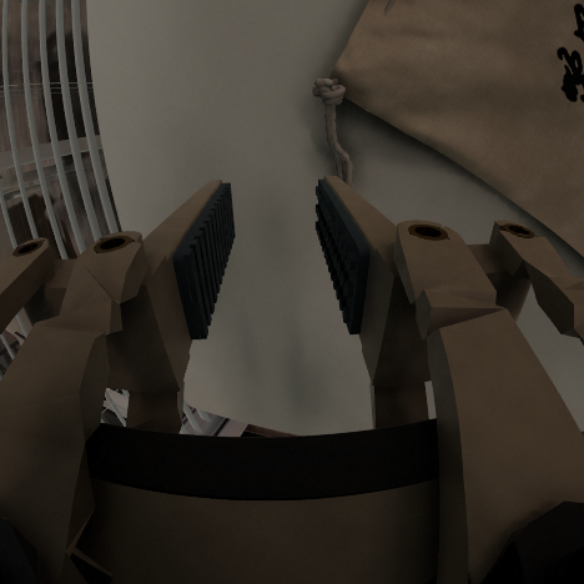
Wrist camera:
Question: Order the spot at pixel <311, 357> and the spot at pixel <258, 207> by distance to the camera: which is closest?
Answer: the spot at pixel <258, 207>

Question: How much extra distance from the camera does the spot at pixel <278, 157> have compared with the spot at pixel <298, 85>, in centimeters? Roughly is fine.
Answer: 3cm

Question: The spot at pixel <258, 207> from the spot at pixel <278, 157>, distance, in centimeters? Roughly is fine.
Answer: 4cm

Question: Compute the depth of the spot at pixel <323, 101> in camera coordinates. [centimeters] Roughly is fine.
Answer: 14cm

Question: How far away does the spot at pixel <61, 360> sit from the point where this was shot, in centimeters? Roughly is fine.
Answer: 2cm

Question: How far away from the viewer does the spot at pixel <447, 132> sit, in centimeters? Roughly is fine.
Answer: 14cm

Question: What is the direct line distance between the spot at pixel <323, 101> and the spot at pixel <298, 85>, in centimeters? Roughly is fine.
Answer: 4cm

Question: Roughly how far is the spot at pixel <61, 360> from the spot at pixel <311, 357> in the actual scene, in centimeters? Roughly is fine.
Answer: 24cm

